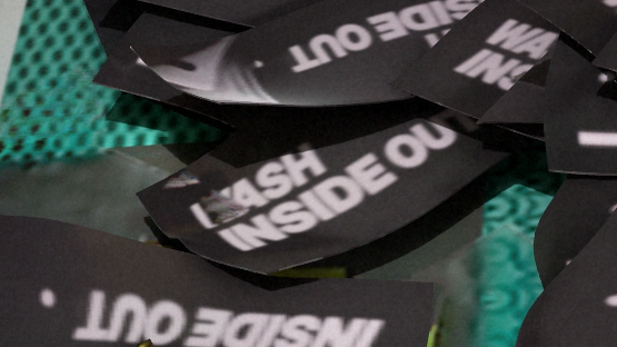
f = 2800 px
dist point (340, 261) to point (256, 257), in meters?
0.017 meters.

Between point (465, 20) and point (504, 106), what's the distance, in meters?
0.030 meters.

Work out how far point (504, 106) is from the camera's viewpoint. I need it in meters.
0.493 meters.

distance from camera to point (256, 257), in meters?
0.486 meters.

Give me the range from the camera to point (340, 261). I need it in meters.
0.495 meters.

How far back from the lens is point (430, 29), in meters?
0.522 meters.

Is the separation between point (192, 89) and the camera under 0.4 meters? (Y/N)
N.

